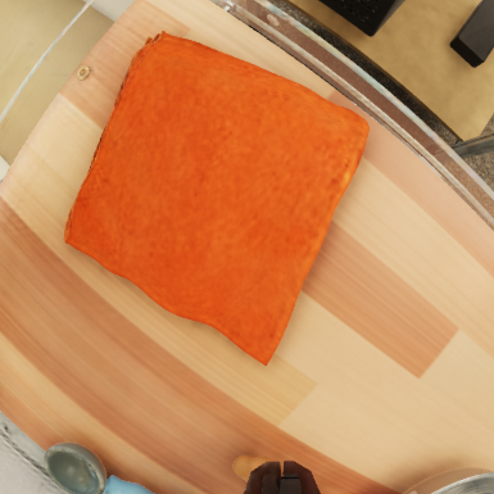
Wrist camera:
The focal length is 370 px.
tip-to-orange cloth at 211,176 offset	3 centimetres to the left; 12 centimetres up; 3 centimetres forward
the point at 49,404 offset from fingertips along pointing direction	3 centimetres
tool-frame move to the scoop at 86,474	10 centimetres to the left; 3 centimetres down; 3 centimetres forward
